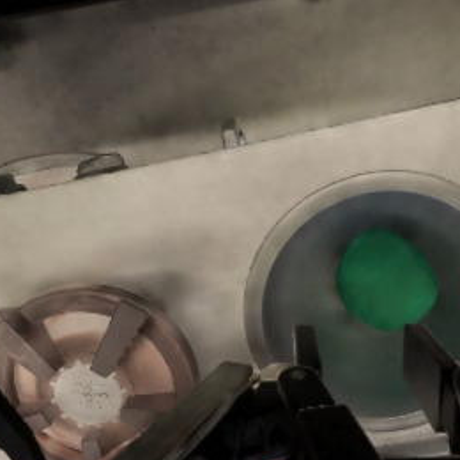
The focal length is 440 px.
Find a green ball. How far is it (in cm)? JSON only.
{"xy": [370, 268], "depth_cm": 26.1}
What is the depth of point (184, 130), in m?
0.653
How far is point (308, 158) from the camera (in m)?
0.236
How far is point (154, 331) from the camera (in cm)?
25.3
